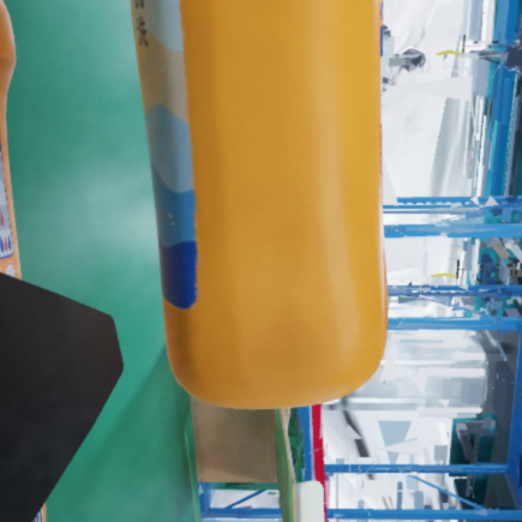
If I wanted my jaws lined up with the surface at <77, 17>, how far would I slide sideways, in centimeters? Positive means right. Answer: -18.9
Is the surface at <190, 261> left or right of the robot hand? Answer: left
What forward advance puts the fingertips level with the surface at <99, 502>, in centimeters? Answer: 23.4
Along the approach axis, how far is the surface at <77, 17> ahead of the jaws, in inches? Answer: 14.2
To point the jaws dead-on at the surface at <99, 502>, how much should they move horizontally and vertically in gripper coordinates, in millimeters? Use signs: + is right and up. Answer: [-193, -322]
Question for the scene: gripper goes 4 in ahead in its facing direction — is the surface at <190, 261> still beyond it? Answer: no
